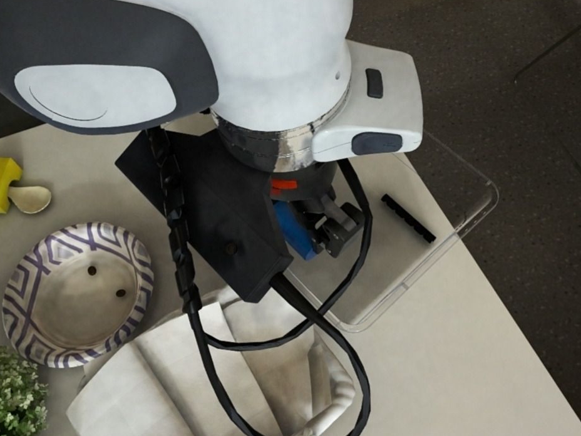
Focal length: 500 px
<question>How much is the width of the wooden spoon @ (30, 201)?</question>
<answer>45mm</answer>
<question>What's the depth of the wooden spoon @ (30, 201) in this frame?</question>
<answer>595mm</answer>
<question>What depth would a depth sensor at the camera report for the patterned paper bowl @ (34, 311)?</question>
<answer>516mm</answer>
